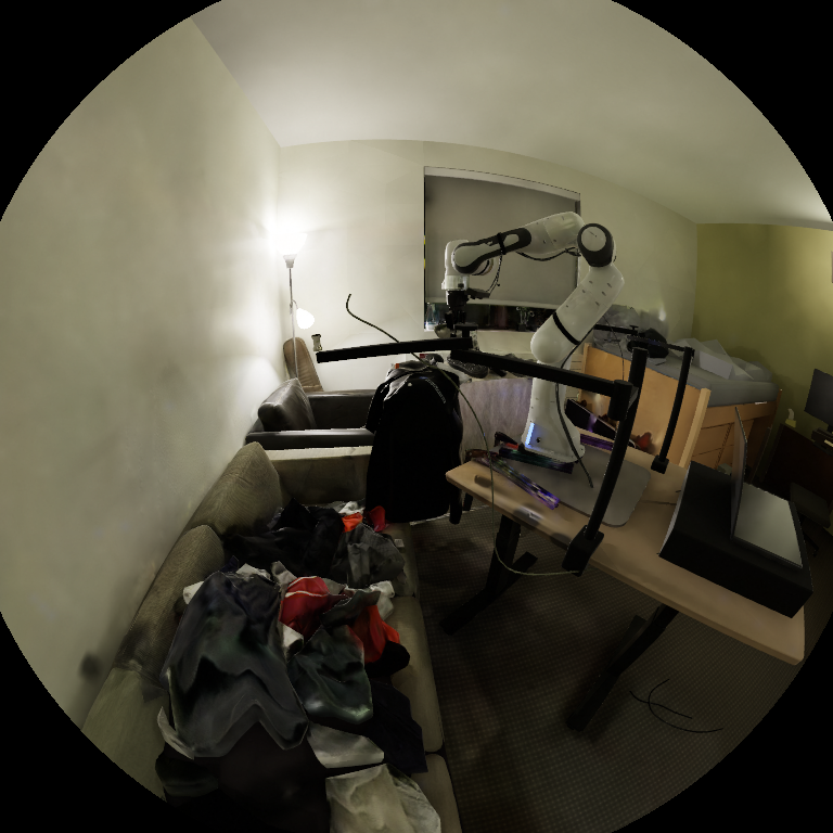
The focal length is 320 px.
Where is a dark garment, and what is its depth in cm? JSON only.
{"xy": [331, 654], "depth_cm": 57.9}
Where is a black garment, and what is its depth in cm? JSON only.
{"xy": [423, 461], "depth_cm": 121.9}
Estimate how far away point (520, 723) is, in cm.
76.3
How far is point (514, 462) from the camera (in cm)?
97.5
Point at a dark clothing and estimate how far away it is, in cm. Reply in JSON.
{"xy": [228, 665], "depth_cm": 37.5}
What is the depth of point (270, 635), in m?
0.54
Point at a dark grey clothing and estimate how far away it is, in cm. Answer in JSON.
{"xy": [373, 551], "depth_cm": 101.7}
